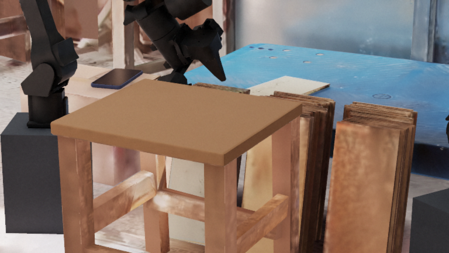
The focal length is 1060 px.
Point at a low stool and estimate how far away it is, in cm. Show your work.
Position in the image: (137, 108)
Opposite edges: (59, 165), (299, 165)
Size in pixels = 299 − 59 = 240 px
True size ≈ 37.2 cm
Distance = focal length × true size / size in pixels = 1060 × 37.2 / 240 = 164.3 cm
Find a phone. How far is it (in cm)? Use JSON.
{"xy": [111, 79], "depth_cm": 221.0}
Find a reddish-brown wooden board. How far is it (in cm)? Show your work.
Position in the image: (373, 170)
Opposite edges: (329, 186), (394, 194)
Size in pixels = √((394 − 329)² + (194 − 186)²) = 65 px
True size ≈ 11.0 cm
Distance = focal length × true size / size in pixels = 1060 × 11.0 / 65 = 179.4 cm
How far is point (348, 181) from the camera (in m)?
1.740
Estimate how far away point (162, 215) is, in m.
1.809
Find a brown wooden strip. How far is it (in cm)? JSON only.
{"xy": [406, 175], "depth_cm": 172.6}
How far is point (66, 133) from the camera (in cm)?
153.5
